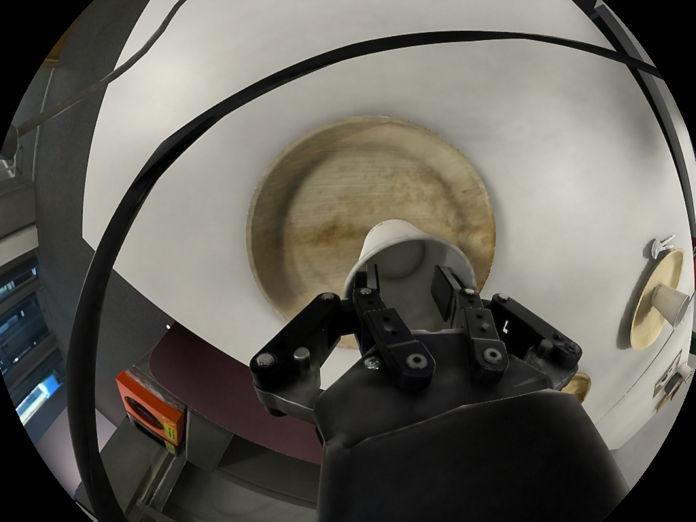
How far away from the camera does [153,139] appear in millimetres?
230

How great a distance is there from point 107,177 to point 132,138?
0.298 ft

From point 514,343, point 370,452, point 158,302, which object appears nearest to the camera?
point 370,452

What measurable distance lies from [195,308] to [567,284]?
0.536 m

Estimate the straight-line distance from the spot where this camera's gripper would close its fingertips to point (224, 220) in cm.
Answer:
21.3

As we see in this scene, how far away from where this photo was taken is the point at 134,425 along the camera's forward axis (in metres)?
0.746

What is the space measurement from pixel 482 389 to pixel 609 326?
51.0 centimetres

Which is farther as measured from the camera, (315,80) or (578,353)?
(315,80)

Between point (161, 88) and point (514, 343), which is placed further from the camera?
point (161, 88)

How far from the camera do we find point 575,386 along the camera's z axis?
0.328 metres

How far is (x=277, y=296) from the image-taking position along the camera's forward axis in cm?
26.3

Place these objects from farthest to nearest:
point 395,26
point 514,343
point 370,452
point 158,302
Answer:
point 158,302
point 395,26
point 514,343
point 370,452

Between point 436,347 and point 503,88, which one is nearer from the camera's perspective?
point 436,347

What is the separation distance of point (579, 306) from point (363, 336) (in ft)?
1.279

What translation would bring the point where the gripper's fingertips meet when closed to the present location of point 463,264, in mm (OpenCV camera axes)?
(26, -8, -38)

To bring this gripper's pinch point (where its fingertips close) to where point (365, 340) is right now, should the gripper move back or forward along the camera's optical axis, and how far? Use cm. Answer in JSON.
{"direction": "back", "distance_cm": 6.1}

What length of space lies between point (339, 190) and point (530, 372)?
0.218m

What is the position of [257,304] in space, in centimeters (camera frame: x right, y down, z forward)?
(-11.5, 5.5, 30.2)

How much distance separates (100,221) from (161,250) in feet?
0.562

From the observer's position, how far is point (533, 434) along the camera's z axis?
25mm

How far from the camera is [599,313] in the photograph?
0.885 feet

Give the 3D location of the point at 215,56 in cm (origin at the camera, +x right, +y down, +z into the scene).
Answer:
(-15.1, -23.5, 19.1)

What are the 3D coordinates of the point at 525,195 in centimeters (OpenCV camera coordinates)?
(19.7, -7.3, 22.5)

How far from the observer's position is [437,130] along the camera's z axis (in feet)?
0.698

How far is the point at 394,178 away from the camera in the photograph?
0.232 metres

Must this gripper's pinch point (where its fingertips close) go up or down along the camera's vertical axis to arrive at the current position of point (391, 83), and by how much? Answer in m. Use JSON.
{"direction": "up", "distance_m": 0.182}

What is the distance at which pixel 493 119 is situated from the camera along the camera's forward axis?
7.88 inches
